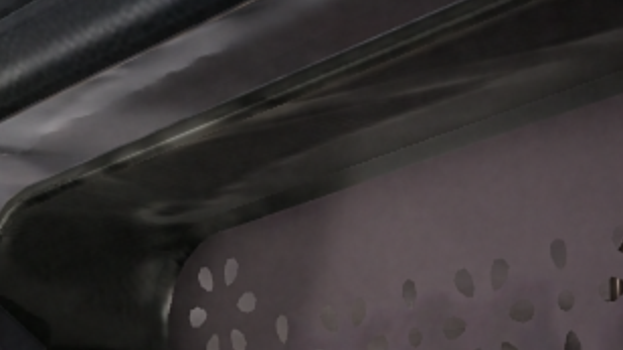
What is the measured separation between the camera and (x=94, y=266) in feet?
1.757

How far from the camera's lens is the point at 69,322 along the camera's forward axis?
0.533 meters

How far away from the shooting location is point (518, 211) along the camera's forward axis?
0.454 m

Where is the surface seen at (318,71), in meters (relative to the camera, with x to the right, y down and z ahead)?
(0.002, -0.023, 0.417)

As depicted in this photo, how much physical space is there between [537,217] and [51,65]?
0.121 meters

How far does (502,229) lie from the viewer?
45.7 cm

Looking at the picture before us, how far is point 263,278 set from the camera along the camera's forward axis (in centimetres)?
52.1

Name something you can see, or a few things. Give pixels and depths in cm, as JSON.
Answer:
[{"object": "black cart tray", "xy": [439, 142], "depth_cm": 47.1}]

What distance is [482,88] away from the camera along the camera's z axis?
43.2 cm

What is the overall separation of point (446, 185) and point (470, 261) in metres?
0.021

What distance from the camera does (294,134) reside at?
17.94 inches

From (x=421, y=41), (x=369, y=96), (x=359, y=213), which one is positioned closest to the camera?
(x=421, y=41)

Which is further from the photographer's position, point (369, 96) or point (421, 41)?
point (369, 96)

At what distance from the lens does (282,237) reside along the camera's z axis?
516 millimetres

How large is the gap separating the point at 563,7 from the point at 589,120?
64 millimetres

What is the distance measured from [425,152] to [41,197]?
10.5 centimetres

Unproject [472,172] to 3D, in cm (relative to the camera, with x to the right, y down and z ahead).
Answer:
(4.0, -0.1, 46.6)
